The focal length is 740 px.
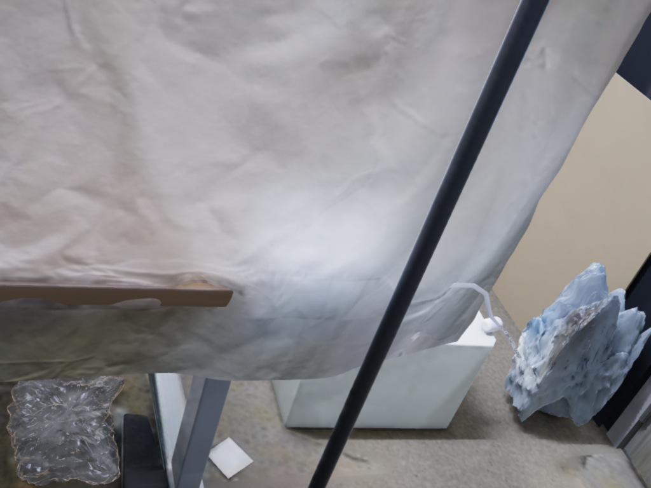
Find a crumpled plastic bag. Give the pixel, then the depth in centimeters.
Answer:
[590, 324], 179.7 centimeters

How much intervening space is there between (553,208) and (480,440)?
0.753 meters

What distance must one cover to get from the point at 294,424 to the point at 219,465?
22.1cm

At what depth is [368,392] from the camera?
0.878 m

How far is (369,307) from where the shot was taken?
0.851 meters

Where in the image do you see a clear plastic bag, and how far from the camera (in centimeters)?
[79,437], 153.5 centimeters

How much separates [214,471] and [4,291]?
1.040 meters

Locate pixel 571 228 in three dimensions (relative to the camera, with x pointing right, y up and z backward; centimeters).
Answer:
(72.4, 4.6, -217.9)

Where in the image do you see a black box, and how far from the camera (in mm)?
(135, 451), 1583 mm

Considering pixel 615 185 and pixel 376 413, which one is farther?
pixel 615 185

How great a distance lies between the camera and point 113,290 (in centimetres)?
74.5

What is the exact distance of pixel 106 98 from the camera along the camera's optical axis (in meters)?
0.628

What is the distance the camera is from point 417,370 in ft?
5.785

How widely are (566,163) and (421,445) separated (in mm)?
950

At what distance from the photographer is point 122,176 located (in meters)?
0.676

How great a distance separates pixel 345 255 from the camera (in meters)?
0.779

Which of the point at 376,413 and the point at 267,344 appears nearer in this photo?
the point at 267,344

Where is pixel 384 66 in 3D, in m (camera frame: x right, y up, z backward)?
(0.053, 0.160, -0.668)

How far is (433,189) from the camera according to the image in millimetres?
776

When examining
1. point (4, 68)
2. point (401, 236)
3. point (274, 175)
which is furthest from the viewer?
point (401, 236)
